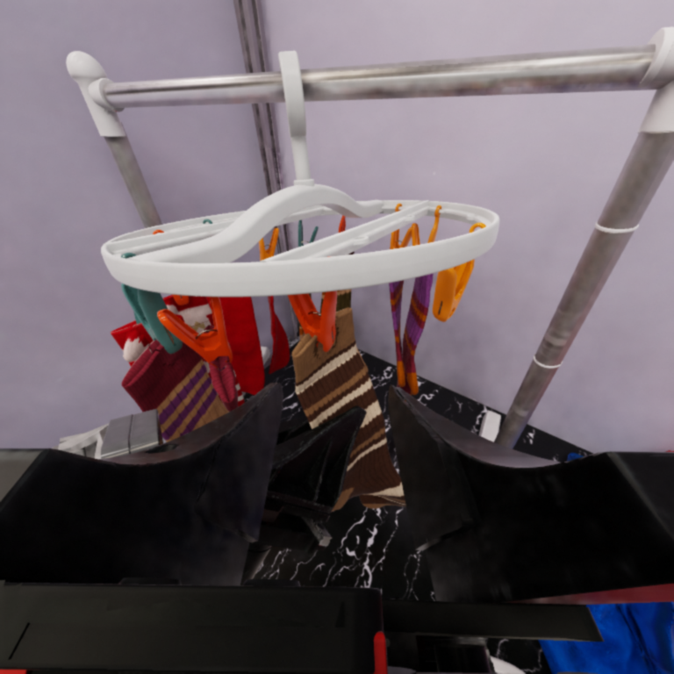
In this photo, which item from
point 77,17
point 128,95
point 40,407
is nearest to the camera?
point 128,95

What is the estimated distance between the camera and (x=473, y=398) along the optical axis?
0.658m

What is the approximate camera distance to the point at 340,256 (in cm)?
13.4

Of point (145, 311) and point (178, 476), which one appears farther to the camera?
point (145, 311)

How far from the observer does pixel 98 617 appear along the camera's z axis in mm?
23

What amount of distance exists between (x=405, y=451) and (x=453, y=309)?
0.163 metres

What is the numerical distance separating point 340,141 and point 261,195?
204 mm

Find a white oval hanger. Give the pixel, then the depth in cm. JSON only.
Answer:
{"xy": [178, 251], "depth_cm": 16.6}

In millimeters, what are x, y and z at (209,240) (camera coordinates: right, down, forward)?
(-84, -64, 187)

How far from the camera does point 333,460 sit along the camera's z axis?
0.233m

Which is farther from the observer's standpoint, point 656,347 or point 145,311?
point 656,347

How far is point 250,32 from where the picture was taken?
1.497 ft

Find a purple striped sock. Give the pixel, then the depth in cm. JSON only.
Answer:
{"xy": [394, 304], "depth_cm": 41.0}

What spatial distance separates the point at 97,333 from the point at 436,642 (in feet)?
1.876

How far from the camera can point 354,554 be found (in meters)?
0.437

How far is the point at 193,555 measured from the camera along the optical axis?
69 mm

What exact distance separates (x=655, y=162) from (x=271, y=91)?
0.877 feet

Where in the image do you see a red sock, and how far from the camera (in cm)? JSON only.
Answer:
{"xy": [279, 353], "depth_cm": 55.1}

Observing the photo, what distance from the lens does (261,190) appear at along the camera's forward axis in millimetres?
610

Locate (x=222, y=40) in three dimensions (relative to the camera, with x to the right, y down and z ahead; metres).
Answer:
(-0.183, -0.472, 0.453)
